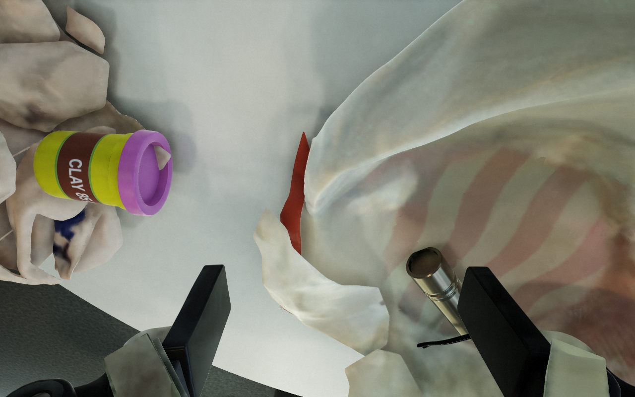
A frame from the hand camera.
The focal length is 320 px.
- What distance is the spot at 194,8 from the camera at?
[1] 3.8 centimetres
[2] 7.8 centimetres
[3] 15.8 centimetres
[4] 32.2 centimetres
- 3
- Are the camera and the spot at 290,311 separated by more than 40 centimetres?
[1] Yes
[2] No
- 2
- What is the depth value of the spot at 521,286?
[1] 13.5 centimetres
[2] 23.2 centimetres
- 2
